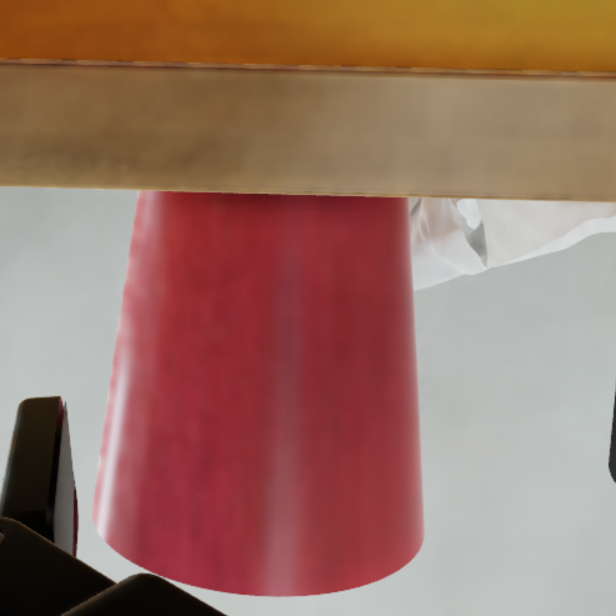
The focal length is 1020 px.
end effector tip to the red plastic cup at column 230, row 484 distance ... 4 centimetres.
end effector tip to the spot at column 347, row 314 distance ... 3 centimetres.
end effector tip to the spot at column 579, row 220 distance ... 12 centimetres.
end effector tip to the spot at column 249, row 407 distance ... 3 centimetres.
